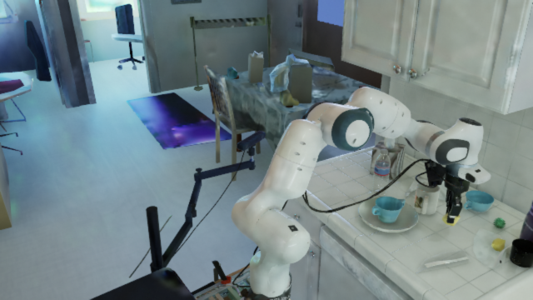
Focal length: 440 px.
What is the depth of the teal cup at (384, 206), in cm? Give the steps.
Actual span ≈ 9.4 cm
Endpoints: (375, 202), (399, 213)
Span in pixels = sqrt((399 - 375)^2 + (213 - 202)^2) = 26 px
Depth = focal length * actual span / span in pixels = 440 * 9.4 / 26 = 159.1 cm
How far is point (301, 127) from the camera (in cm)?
108.7
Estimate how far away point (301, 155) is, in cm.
108.3
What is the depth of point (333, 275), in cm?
174.5
